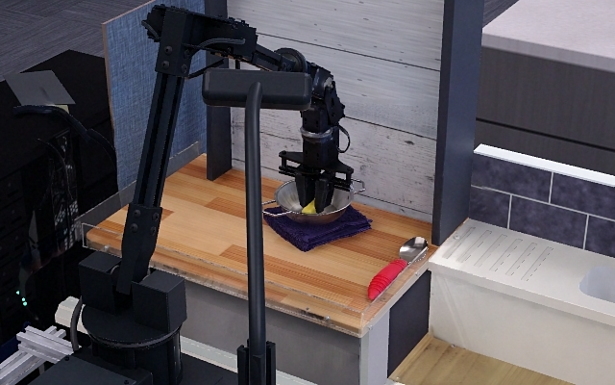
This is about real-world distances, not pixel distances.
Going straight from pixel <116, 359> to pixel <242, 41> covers 13.0 inches.
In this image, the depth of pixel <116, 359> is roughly 45.1 inches.
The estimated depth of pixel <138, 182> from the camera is 44.6 inches.
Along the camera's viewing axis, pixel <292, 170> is 57.5 inches out.
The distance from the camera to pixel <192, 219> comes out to 59.1 inches.
